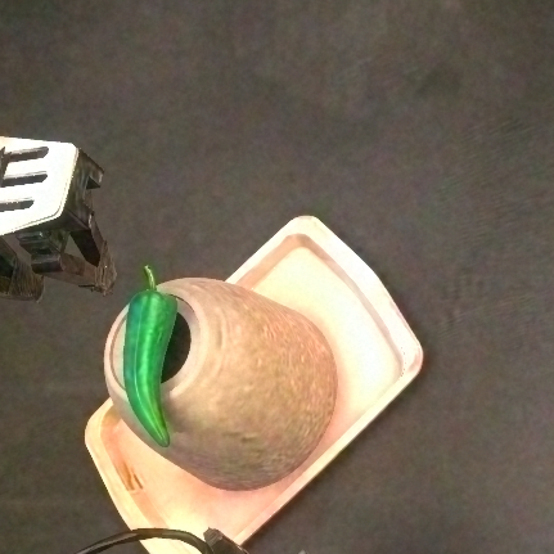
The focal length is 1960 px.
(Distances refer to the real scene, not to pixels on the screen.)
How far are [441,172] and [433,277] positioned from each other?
2.74 inches

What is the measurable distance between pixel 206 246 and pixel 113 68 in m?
0.176

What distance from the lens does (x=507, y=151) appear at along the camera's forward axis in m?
1.215

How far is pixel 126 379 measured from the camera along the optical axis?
113.6 cm

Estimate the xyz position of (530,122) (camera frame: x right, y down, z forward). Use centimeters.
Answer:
(15.7, -9.5, 121.3)

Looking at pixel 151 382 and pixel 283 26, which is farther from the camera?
pixel 283 26

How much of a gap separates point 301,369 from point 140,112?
0.923 feet

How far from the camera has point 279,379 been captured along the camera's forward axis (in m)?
1.170

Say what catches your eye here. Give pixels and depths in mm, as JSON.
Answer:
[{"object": "green chili pepper", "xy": [143, 370], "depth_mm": 1131}]

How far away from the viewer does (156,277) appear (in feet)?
4.346

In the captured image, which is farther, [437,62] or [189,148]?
[189,148]

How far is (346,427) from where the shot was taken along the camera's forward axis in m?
1.207

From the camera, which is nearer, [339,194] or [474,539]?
[474,539]

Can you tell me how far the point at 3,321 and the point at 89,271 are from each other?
1.192 feet

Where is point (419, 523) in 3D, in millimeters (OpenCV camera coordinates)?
(84, 146, 1162)

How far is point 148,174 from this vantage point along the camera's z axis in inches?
53.46

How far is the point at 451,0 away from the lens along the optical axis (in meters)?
1.274

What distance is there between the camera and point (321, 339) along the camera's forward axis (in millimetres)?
1227
